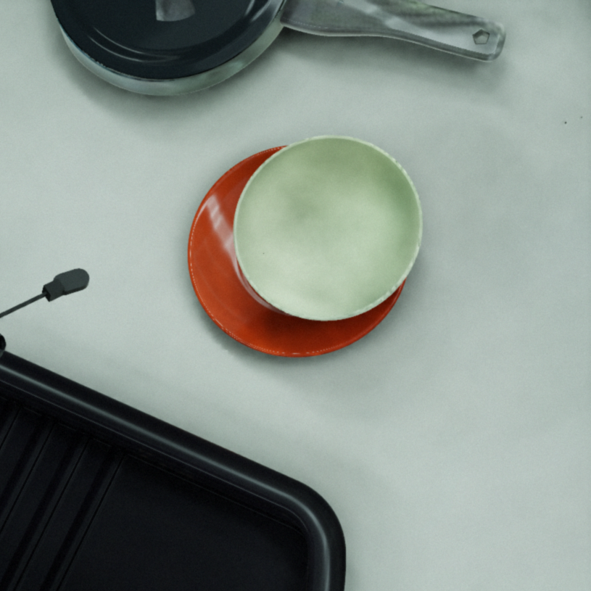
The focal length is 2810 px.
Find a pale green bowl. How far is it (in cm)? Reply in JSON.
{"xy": [295, 228], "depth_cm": 124.4}
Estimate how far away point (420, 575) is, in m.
1.212
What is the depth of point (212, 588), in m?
1.227
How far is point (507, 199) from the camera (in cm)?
124.0
